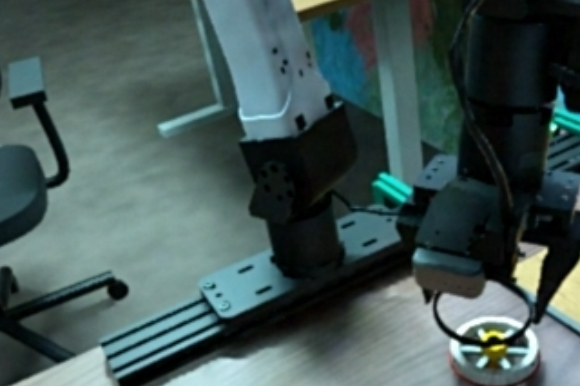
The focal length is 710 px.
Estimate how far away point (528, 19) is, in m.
0.40
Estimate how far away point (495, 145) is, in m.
0.43
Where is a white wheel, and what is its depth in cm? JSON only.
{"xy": [483, 372], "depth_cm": 52.2}
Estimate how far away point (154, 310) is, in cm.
196.1
